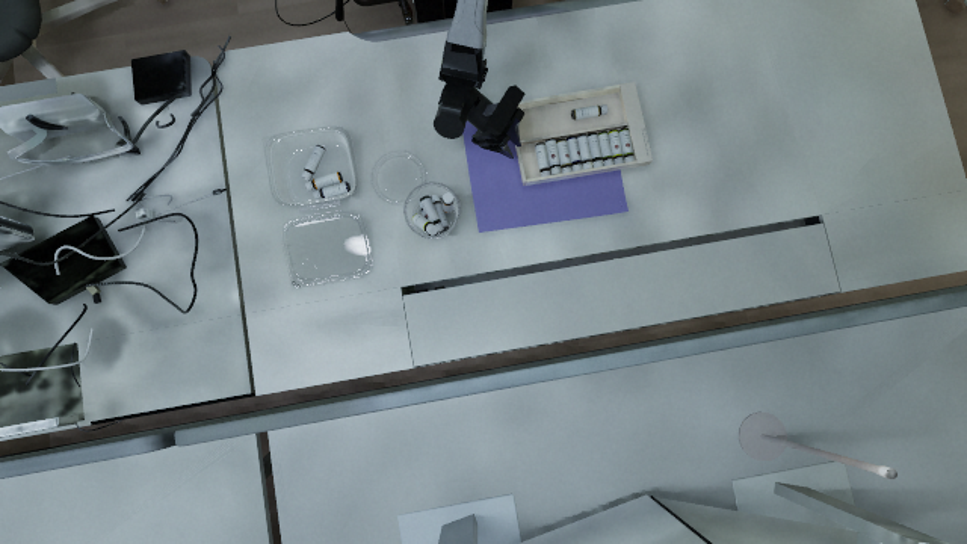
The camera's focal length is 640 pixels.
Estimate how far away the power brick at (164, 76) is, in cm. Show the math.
Real span ≈ 12.3 cm
Edges: (133, 82), (190, 72)
Span in the image = √((190 - 133)² + (82 - 72)²) = 58 px
Distance = focal length × real span / span in the image = 640 × 12.3 / 58 = 135.7 cm
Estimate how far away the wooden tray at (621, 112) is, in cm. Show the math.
Real span ≈ 18.9 cm
Edges: (573, 92), (587, 174)
Span in the image = √((587 - 573)² + (174 - 92)²) = 83 px
Distance = focal length × real span / span in the image = 640 × 18.9 / 83 = 145.7 cm
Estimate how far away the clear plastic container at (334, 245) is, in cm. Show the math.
Real span ≈ 18.1 cm
Edges: (284, 254), (369, 240)
Span in the image = √((369 - 284)² + (254 - 240)²) = 86 px
Distance = focal length × real span / span in the image = 640 × 18.1 / 86 = 134.7 cm
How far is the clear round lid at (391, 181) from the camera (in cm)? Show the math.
Real span ≈ 12.5 cm
Edges: (377, 196), (417, 155)
Span in the image = √((417 - 377)² + (196 - 155)²) = 57 px
Distance = focal length × real span / span in the image = 640 × 12.5 / 57 = 140.4 cm
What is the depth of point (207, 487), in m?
1.300
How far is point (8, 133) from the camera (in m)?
1.333
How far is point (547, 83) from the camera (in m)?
1.426
